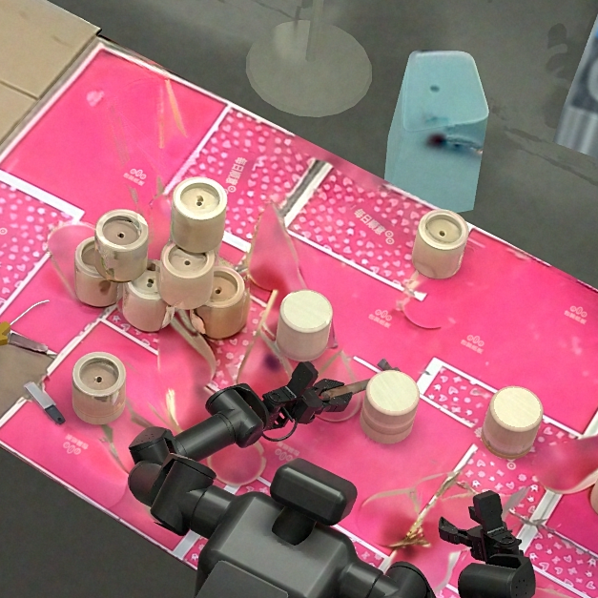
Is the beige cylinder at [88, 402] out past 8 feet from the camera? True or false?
true
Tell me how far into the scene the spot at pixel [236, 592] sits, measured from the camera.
roughly 11.5 feet
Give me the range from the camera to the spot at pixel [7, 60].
roughly 16.8 feet
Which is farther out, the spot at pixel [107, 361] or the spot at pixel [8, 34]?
the spot at pixel [8, 34]
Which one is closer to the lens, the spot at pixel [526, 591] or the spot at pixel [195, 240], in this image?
the spot at pixel [526, 591]
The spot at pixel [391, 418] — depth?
roughly 14.6 feet
